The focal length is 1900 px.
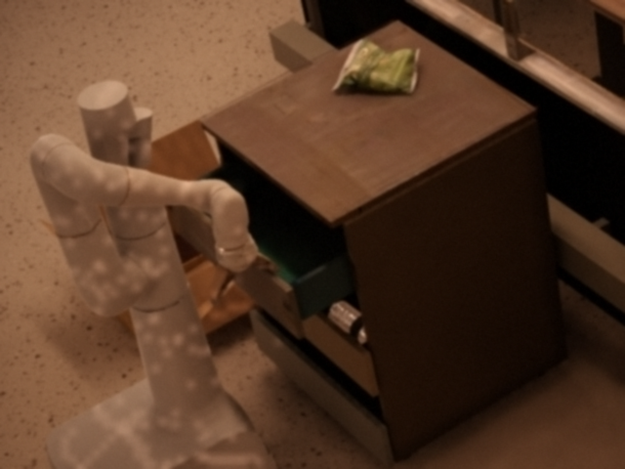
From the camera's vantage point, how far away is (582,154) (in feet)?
16.03

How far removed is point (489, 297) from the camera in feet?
15.78

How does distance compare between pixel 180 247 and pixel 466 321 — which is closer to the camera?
pixel 466 321

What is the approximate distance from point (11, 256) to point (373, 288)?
1.84m

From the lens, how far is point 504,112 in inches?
182.36

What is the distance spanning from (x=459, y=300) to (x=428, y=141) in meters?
0.43

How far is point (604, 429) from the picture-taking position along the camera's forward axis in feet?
16.20

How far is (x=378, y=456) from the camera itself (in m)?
4.89

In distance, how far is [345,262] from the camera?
452.4 cm

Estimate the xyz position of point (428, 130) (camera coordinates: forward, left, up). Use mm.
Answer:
(4632, -282, 254)

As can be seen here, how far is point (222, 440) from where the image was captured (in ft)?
15.59

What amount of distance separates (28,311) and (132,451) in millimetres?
1146

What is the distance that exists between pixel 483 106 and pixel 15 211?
2.11 meters

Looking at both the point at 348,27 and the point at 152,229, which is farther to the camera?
the point at 348,27

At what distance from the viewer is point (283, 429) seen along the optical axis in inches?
203.19

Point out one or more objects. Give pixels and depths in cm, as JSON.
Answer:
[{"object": "green chip bag", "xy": [357, 71], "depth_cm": 480.5}]

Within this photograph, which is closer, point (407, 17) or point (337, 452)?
point (337, 452)

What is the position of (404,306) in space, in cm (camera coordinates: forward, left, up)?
(465.1, -22.6, -17.6)
